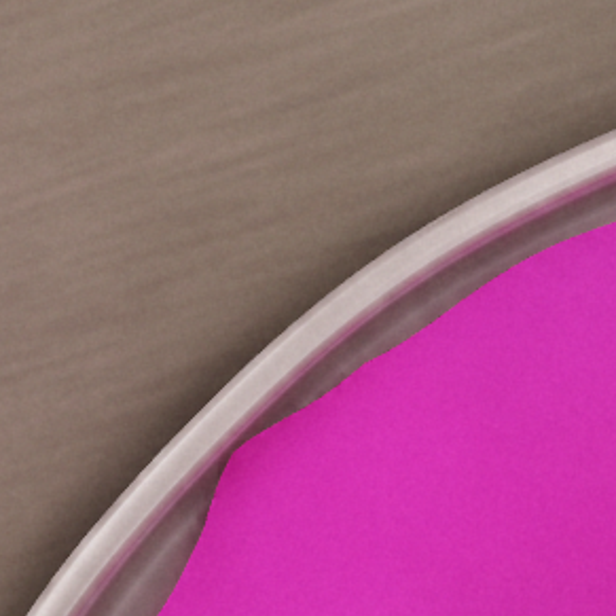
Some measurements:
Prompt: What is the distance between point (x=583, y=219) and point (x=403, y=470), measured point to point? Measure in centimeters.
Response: About 4.3 centimeters, straight-line.

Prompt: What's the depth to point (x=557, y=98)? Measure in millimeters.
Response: Approximately 200 millimeters.

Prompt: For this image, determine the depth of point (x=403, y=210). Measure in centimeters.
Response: 19.9 centimeters, roughly.

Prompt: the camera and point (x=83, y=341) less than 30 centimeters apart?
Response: yep

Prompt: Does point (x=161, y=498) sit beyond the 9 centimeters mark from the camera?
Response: yep

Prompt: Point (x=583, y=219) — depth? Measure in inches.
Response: It's about 7.7 inches away.

